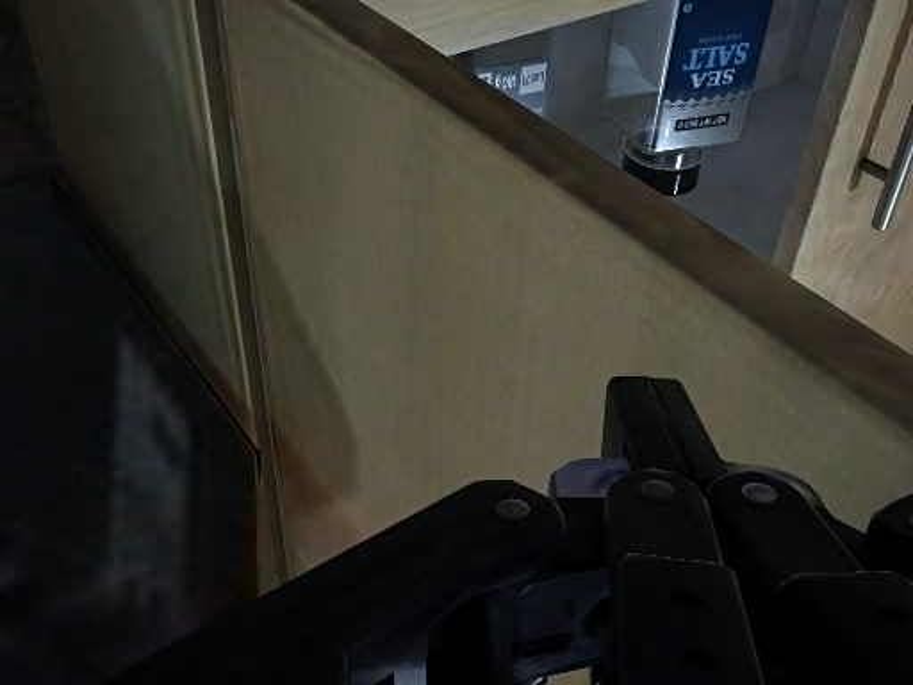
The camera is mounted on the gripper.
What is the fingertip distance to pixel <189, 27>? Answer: 27.6 cm
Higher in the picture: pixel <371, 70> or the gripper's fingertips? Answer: pixel <371, 70>
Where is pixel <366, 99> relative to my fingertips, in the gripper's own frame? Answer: left: 5.9 cm, then up: 3.3 cm, then forward: 14.9 cm
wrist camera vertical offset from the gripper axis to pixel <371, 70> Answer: up: 4.2 cm
